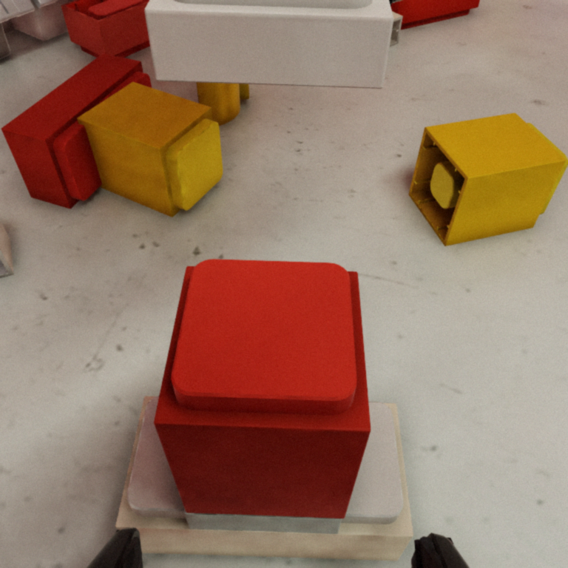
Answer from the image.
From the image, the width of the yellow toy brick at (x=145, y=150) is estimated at 0.054 m.
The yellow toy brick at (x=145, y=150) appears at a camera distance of 0.188 m.
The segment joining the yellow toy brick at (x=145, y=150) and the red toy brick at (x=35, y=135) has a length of 0.039 m.
